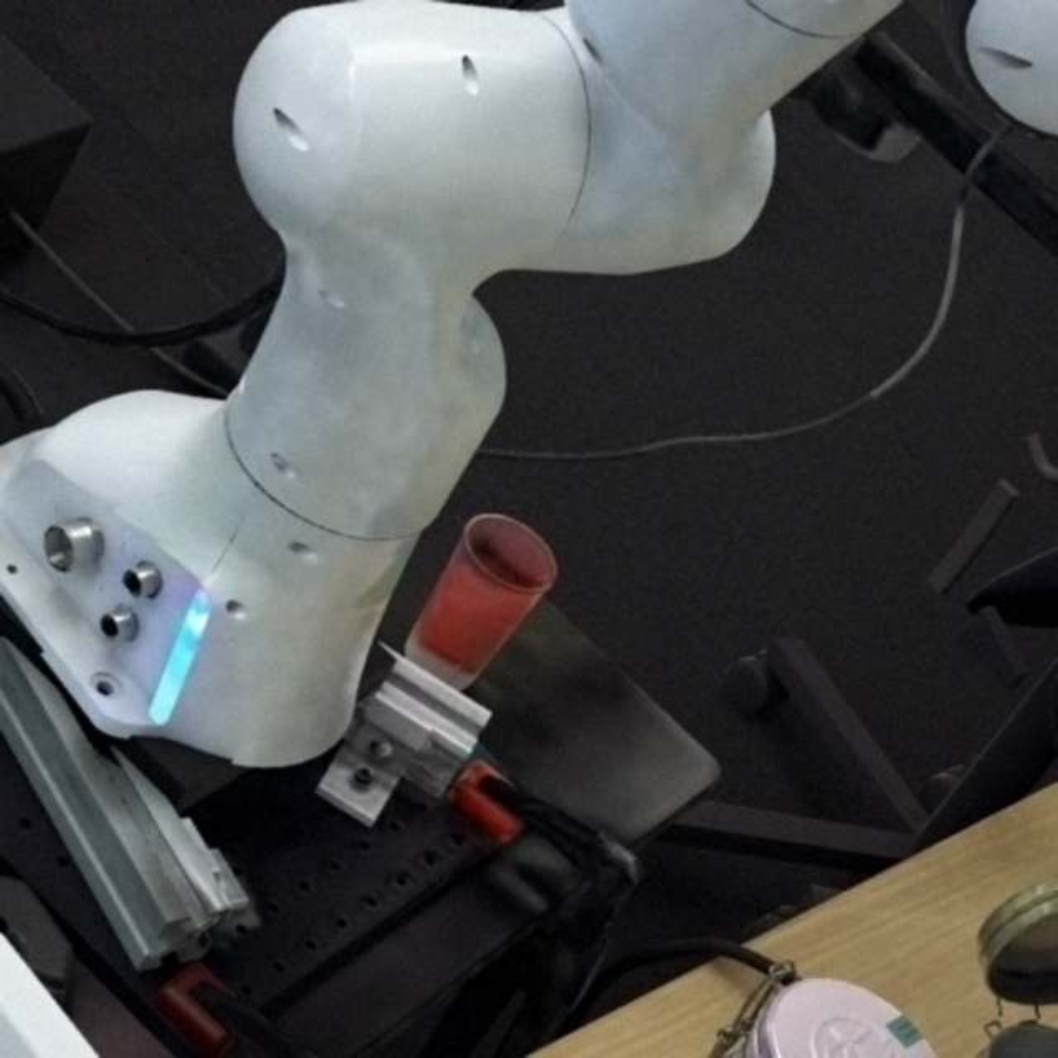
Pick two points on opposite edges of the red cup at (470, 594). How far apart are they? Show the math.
Actual size ≈ 4.8 cm
Edges: (441, 576), (517, 624)
Size in the image = √((517 - 441)² + (624 - 576)²) = 90 px
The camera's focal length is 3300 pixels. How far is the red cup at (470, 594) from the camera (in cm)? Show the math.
Depth = focal length · actual size / size in the image = 3300 · 4.8 / 90 = 176.0 cm
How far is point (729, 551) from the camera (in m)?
3.321
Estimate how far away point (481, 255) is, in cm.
137.7
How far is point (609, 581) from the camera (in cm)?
319.7
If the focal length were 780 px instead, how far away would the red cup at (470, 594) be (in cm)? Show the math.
Depth = focal length · actual size / size in the image = 780 · 4.8 / 90 = 41.6 cm
